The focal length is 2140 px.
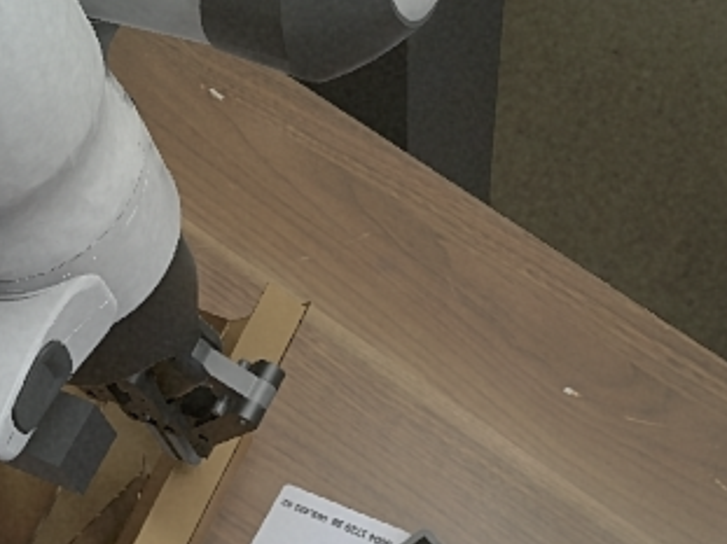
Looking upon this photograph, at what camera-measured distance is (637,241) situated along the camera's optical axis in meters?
2.168

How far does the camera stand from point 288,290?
3.934 ft

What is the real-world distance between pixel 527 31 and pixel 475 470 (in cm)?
118.5

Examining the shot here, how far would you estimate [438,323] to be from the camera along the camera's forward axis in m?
1.189

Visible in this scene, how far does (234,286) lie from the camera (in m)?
1.201

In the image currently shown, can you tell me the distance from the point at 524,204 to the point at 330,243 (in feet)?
3.267

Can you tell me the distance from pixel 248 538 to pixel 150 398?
1.118ft

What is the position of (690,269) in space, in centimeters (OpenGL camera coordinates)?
(32.9, 0.2, -215.4)

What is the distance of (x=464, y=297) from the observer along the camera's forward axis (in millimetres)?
1195

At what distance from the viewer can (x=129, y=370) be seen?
768 millimetres

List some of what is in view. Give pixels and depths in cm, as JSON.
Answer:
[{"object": "white card", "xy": [302, 533], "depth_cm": 98.0}]

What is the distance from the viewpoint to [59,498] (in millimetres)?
1145

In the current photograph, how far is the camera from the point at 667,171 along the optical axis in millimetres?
2201

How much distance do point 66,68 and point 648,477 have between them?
588mm

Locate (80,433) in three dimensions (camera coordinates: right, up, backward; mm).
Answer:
(-95, -54, -714)
